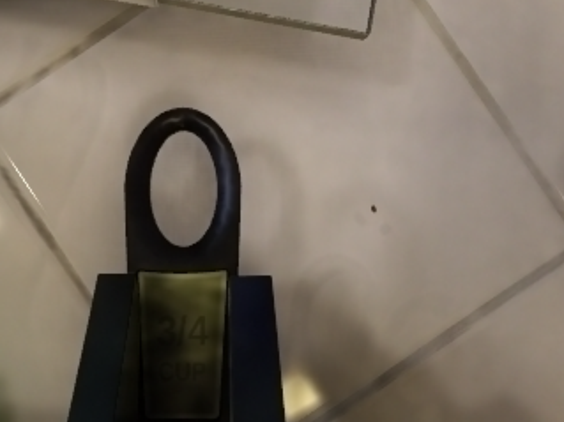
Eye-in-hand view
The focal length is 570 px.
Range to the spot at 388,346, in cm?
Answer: around 14.5cm
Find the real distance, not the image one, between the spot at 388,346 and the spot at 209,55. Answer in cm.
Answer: around 8.5cm
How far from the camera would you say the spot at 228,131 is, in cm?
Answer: around 14.2cm
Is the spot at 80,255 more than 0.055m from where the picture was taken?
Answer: yep
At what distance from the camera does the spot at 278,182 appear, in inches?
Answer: around 5.6in
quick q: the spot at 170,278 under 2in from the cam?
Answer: nope
